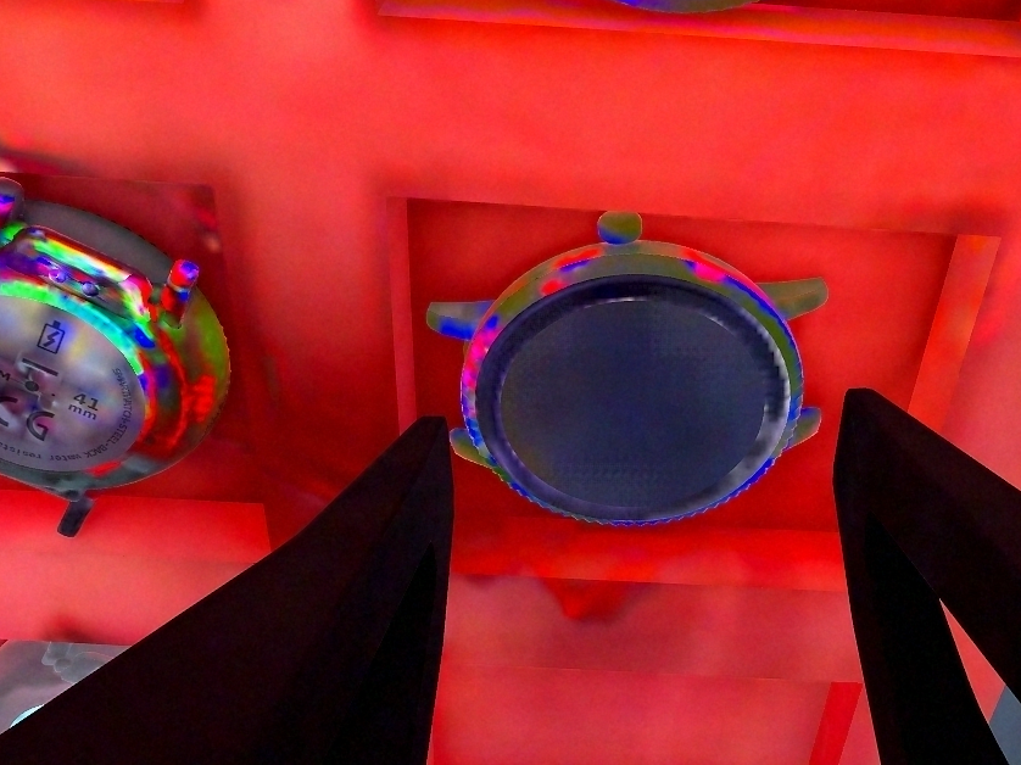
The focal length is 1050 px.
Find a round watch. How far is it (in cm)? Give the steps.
Pixel: (614, 437)
Endpoints: (464, 359), (802, 379)
Size in pixels = √((802 - 464)² + (379 - 359)²) = 339 px
True size ≈ 4.1 cm
Distance = focal length · true size / size in pixels = 1050 · 4.1 / 339 = 12.7 cm
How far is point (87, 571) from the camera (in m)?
0.147
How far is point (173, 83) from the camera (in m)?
0.107
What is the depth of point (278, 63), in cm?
10.6
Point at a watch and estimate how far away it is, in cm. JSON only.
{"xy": [140, 346], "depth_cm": 12.7}
